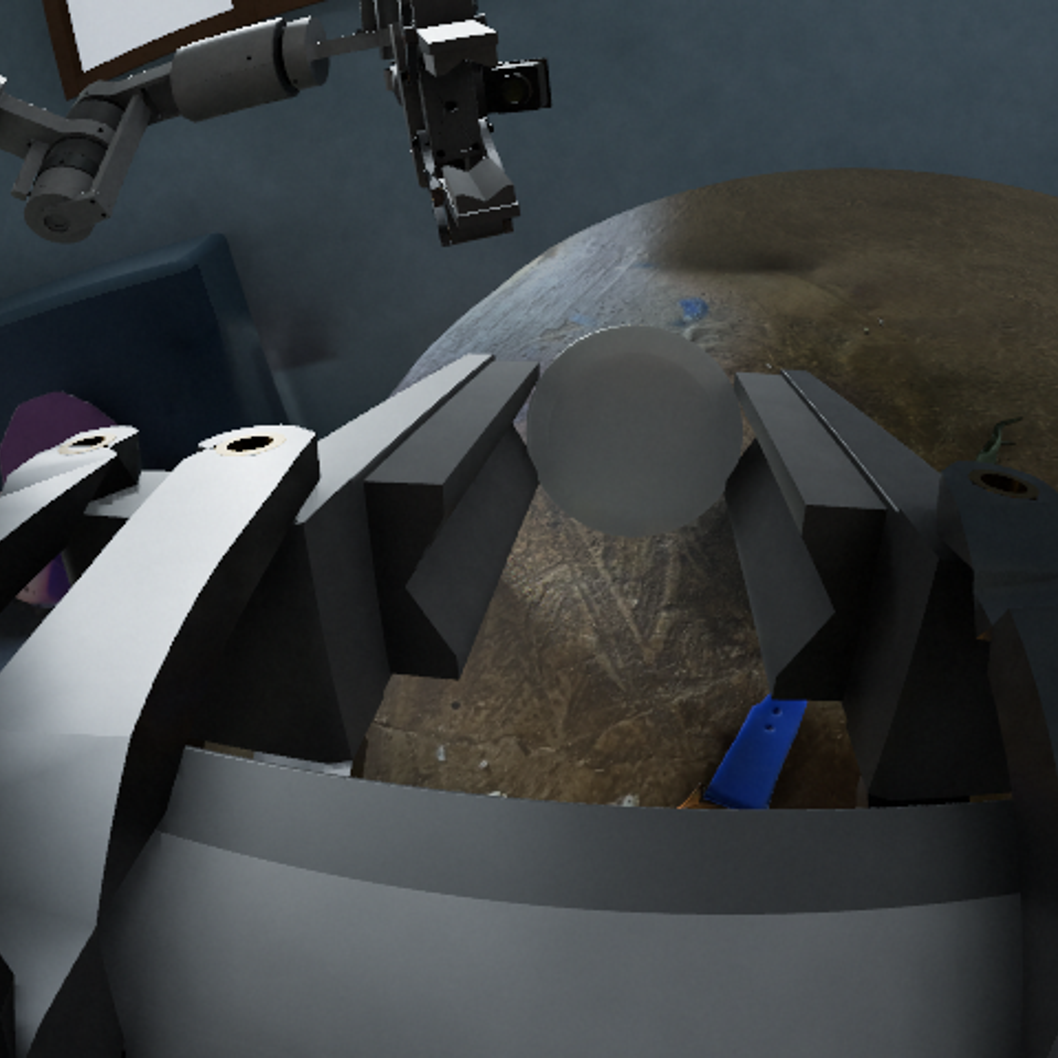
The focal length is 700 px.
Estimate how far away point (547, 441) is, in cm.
11.1
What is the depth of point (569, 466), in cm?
11.2
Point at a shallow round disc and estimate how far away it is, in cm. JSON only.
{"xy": [635, 393], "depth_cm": 10.8}
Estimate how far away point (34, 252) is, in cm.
113.2
